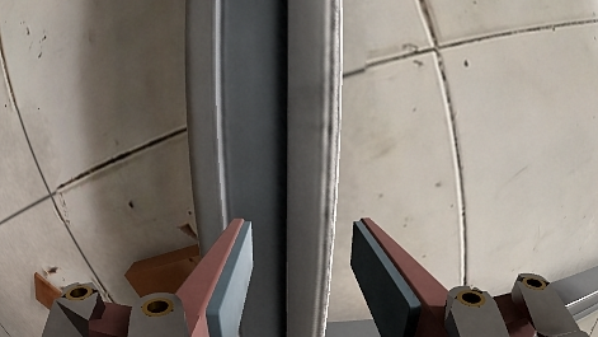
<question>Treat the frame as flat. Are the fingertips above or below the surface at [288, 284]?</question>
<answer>above</answer>
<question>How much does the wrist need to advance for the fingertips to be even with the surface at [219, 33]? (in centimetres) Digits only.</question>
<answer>2.1</answer>
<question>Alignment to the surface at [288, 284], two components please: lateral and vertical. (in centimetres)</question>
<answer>left 0.5, down 3.3</answer>
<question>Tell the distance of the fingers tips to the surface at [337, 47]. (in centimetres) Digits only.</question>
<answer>8.0</answer>
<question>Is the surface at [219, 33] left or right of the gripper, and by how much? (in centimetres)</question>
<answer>left 3.6</answer>
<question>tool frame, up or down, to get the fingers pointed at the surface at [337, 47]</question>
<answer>up</answer>
